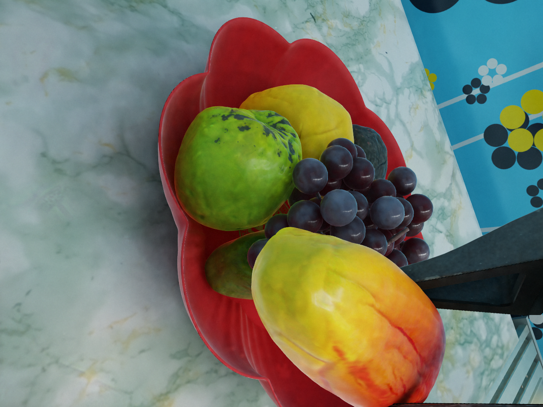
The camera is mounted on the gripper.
<question>How far away does the green fruit at pixel 239,155 sit from the point where this was shot? A rough figure will do.</question>
<answer>27 centimeters.</answer>
<question>What depth would a depth sensor at the camera report for pixel 396,42? A rough figure will do.</question>
<answer>63 centimeters.</answer>
<question>Checking: how far is pixel 435,237 from my camera right now? A rough figure will do.</question>
<answer>58 centimeters.</answer>
<question>Pixel 541,17 is how far from the camera? A rough figure will do.</question>
<answer>64 centimeters.</answer>
<question>quick check: pixel 402,285 or pixel 122,11 closer to cam?</question>
<answer>Pixel 402,285.</answer>
<question>Does pixel 188,0 appear deeper in the image than pixel 59,115? Reply YES or NO.</question>
<answer>YES.</answer>
<question>Find the real distance, not the image one, between pixel 396,42 and the green fruit at pixel 239,155. A rough figure will do.</question>
<answer>42 centimeters.</answer>
